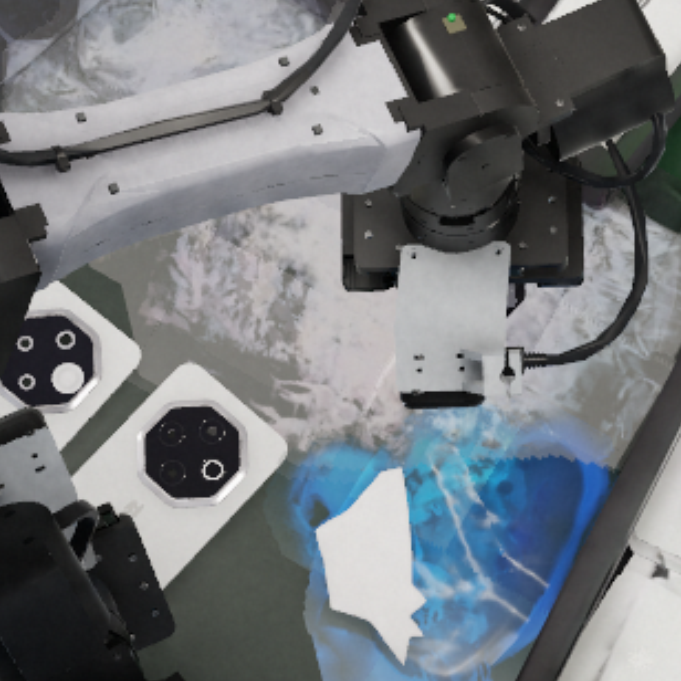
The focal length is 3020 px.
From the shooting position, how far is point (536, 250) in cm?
143.8

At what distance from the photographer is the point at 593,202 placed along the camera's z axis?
5.230ft

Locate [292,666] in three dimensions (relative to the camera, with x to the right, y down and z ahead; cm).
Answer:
(-2.4, 16.3, 153.2)

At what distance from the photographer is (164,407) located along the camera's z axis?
1.574m

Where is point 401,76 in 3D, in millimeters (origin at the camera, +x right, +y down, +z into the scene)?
(25, -110, 1260)

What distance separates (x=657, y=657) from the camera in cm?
150.9

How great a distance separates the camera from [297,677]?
5.022ft

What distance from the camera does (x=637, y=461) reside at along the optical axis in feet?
4.992

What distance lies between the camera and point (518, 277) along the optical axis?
1.453 metres

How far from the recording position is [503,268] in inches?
56.19

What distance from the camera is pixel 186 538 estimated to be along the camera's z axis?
1553mm
